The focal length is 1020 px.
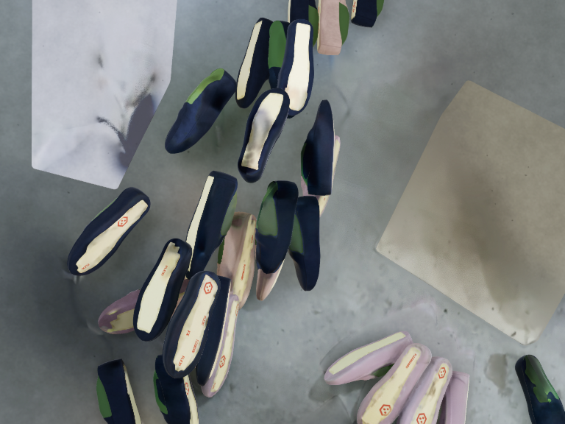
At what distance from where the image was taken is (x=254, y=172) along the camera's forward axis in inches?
94.55

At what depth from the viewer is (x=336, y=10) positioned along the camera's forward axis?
2672 mm

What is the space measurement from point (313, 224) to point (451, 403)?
54.3cm

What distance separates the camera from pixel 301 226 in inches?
96.45

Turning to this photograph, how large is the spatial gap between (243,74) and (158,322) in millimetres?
689

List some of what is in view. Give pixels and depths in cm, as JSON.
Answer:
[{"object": "navy shoe", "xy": [531, 380], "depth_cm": 249.9}, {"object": "lilac shoe", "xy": [411, 364], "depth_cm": 244.2}]

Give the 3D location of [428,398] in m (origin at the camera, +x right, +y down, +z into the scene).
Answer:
(0.348, 0.445, 2.434)

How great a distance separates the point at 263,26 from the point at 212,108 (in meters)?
0.275

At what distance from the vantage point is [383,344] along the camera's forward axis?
8.149 feet

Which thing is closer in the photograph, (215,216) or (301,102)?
(215,216)

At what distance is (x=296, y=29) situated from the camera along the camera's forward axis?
2570mm

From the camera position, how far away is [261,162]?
2409 mm

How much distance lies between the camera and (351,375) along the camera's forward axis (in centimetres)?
243.5

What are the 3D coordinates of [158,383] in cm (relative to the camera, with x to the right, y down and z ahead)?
(-28.0, 38.8, 230.6)

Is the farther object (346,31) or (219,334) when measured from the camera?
(346,31)

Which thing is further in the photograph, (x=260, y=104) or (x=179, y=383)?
(x=260, y=104)

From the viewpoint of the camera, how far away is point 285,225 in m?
2.413

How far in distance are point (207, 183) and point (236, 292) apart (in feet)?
0.893
